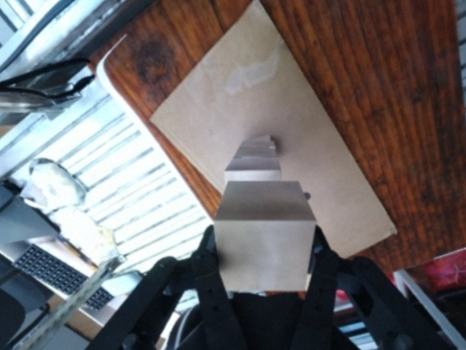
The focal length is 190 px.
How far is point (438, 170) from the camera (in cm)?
44.3
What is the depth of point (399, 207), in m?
0.48
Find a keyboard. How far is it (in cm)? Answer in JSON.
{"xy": [36, 266], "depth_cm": 59.4}
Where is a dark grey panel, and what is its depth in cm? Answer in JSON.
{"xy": [7, 230], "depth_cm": 53.0}
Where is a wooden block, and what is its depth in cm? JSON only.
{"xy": [281, 238], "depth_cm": 11.6}
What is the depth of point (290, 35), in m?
0.34
